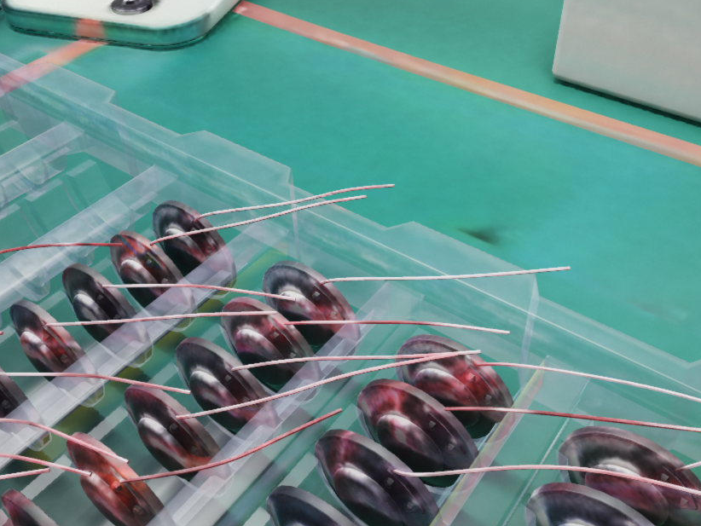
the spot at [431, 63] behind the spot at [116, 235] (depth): 0.16 m.
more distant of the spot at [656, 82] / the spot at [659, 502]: The spot at [656, 82].
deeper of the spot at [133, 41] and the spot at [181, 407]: The spot at [133, 41].
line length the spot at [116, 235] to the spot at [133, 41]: 0.23 m.
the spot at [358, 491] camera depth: 0.19 m.
